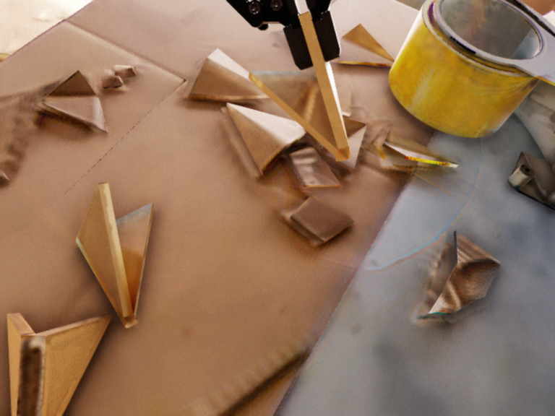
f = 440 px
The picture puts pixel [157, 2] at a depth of 34.8 centimetres.
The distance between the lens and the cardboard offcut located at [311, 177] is 27.1 centimetres.
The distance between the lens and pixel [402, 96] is 31.8 centimetres.
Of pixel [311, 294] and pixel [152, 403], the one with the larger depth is pixel [311, 294].
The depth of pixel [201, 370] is 20.5 centimetres.
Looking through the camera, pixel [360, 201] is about 27.3 centimetres away.
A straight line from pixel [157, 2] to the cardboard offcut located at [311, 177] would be 19.8 centimetres long.
